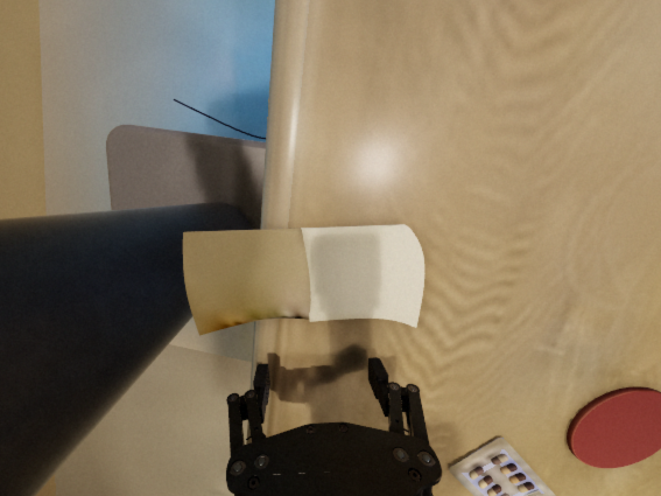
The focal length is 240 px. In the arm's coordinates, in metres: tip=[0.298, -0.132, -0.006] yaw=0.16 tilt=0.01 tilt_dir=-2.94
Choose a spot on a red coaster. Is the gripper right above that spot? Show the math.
Red coaster: at (618, 417)
Going straight down, the gripper lands at: (316, 349)
Error right in the image: about 0.257 m
Error up in the image: about -0.077 m
Image right, in the arm's axes = (cos(yaw), sin(yaw)) = (cos(0.16), sin(0.16)) = (0.987, 0.159)
Image up, in the arm's axes = (-sin(yaw), cos(yaw)) = (-0.159, 0.987)
Move = error right * image right + error up * image up = 0.257 * (0.987, 0.159) + (-0.077) * (-0.159, 0.987) = (0.266, -0.035) m
Goal = tip + move = (0.298, -0.132) + (0.266, -0.035) = (0.564, -0.167) m
Distance to move = sqrt(0.266^2 + (-0.035)^2) = 0.268 m
Lined up (within 0.02 m)? 0.268 >= 0.02, so no
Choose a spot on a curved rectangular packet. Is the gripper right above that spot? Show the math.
Curved rectangular packet: at (350, 287)
Going straight down, the gripper lands at: (316, 349)
Error right in the image: about 0.026 m
Error up in the image: about 0.057 m
Image right, in the arm's axes = (cos(yaw), sin(yaw)) = (cos(0.16), sin(0.16)) = (0.987, 0.159)
Image up, in the arm's axes = (-sin(yaw), cos(yaw)) = (-0.159, 0.987)
Move = error right * image right + error up * image up = 0.026 * (0.987, 0.159) + 0.057 * (-0.159, 0.987) = (0.017, 0.060) m
Goal = tip + move = (0.298, -0.132) + (0.017, 0.060) = (0.315, -0.072) m
Distance to move = sqrt(0.017^2 + 0.060^2) = 0.062 m
Lined up (within 0.02 m)? 0.062 >= 0.02, so no
